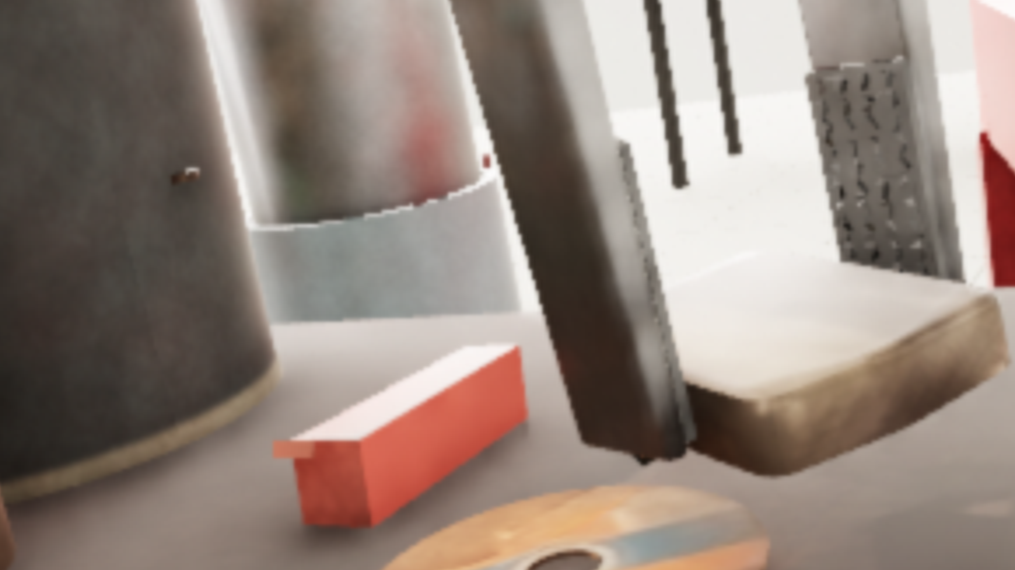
> Tell me the distance from the camera to the red block seen at x=439, y=417. In cm, please. Roughly is fine.
39
> Using depth, how far is the red block seen at x=439, y=417 from the small block seen at x=810, y=396 (cm)? Roughly is fine.
19
> How wide does the red block seen at x=439, y=417 measure (cm)? Roughly is fine.
3
> What's the distance to the small block seen at x=810, y=396 from the camera position (cm)? Roughly is fine.
22
